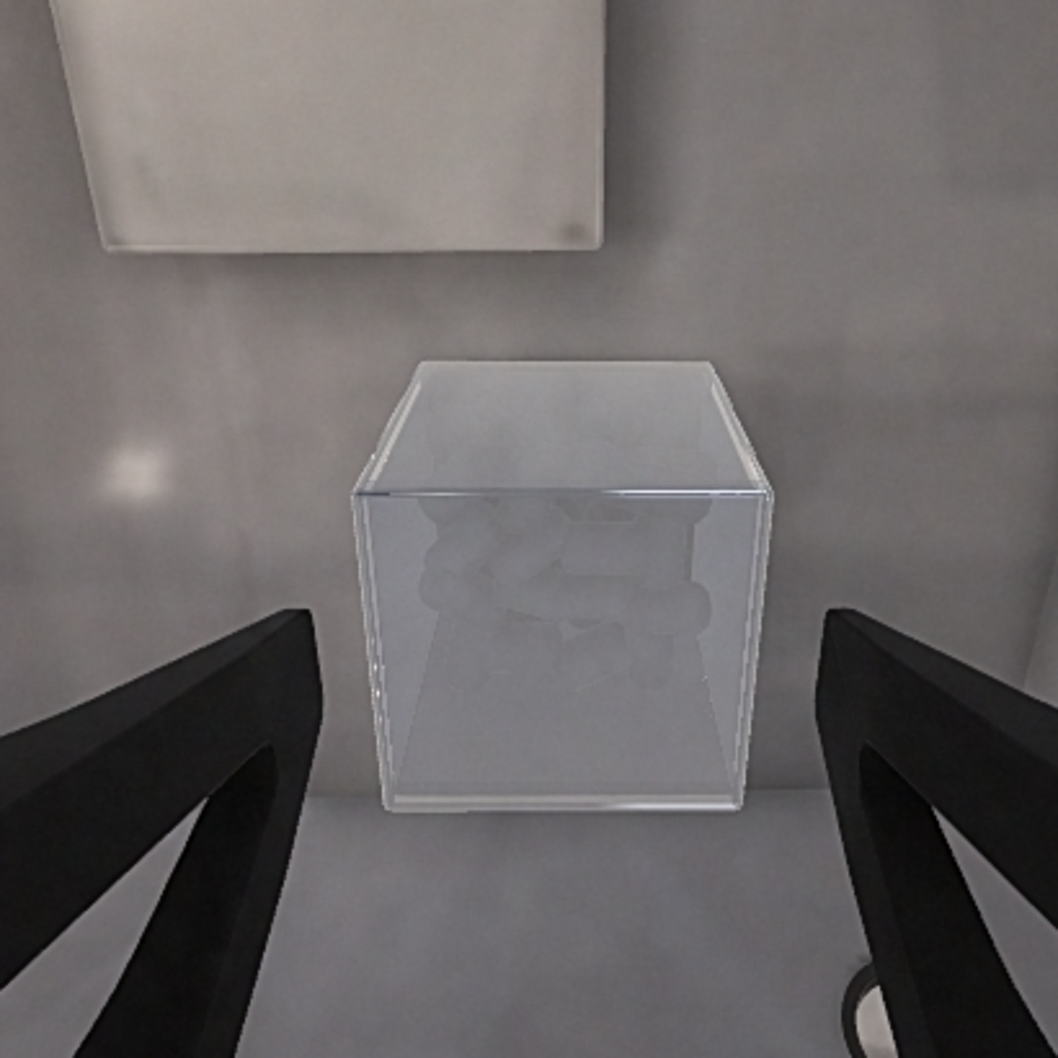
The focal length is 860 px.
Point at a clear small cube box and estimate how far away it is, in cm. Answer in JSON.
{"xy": [507, 623], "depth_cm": 9.2}
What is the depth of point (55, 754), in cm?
5.3
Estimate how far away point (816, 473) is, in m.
0.132
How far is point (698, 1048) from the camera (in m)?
0.115
